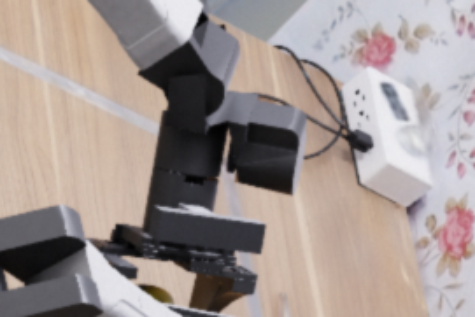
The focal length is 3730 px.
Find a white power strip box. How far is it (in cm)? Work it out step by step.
Pixel: (388, 165)
Endpoints: (369, 66), (400, 204)
Span in pixels = sqrt((400 - 369)^2 + (204 - 66)^2) = 141 px
Physical span ≈ 15.5 cm
Distance = focal length * physical span / span in pixels = 3730 * 15.5 / 141 = 410.0 cm
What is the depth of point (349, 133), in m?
3.957
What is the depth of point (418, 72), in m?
4.071
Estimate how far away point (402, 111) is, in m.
4.008
